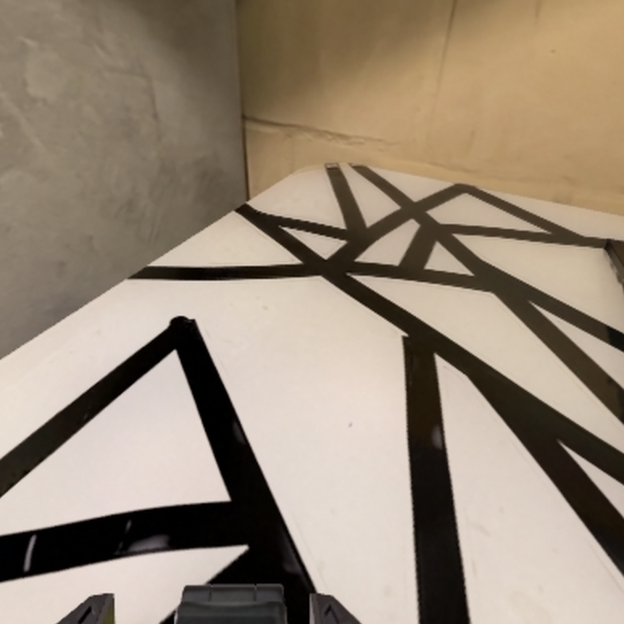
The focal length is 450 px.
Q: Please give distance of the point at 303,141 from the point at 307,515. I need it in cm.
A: approx. 45.8 cm
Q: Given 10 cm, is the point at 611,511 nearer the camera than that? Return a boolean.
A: false
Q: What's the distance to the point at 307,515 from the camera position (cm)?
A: approx. 20.0 cm
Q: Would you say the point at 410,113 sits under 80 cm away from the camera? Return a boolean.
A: true
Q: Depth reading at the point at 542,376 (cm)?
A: approx. 27.5 cm
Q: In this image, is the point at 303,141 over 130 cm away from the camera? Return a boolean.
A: false
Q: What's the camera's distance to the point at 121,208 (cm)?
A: approx. 41.8 cm
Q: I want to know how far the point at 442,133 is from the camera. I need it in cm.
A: approx. 47.8 cm
